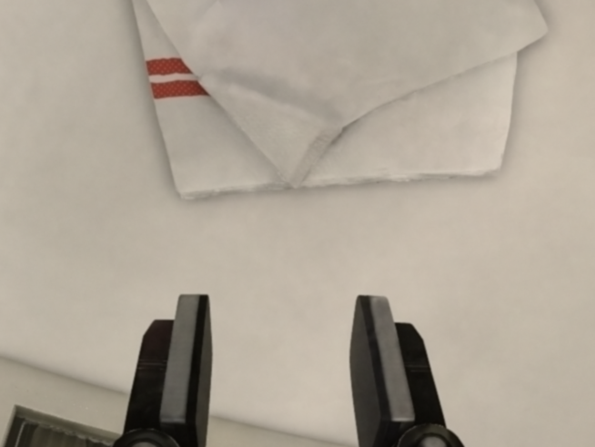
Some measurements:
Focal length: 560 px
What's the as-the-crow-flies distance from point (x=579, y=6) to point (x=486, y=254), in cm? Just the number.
19.3
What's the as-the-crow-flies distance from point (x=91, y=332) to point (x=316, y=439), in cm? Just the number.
24.9
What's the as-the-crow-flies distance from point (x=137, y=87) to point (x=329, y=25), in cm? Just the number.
11.9
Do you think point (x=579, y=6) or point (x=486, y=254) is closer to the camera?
point (x=579, y=6)
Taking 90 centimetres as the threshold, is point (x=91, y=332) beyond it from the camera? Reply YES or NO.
NO
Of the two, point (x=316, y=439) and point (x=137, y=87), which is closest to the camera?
point (x=137, y=87)
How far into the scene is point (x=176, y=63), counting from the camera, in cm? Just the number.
30.5
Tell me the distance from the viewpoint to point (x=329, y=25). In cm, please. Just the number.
29.5
